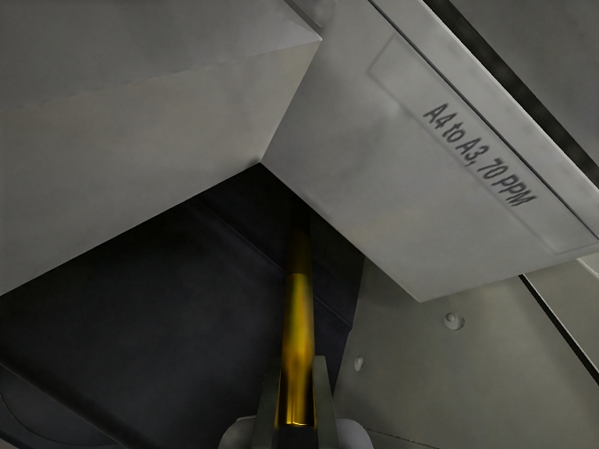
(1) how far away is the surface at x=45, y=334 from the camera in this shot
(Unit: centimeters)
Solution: 8.7 cm
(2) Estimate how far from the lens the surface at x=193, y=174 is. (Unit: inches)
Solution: 2.4 in
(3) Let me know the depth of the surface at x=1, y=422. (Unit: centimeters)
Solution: 11.6 cm
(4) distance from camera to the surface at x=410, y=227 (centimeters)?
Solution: 9.3 cm
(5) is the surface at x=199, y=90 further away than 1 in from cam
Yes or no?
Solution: yes
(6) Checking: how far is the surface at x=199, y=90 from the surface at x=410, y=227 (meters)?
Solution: 0.102 m
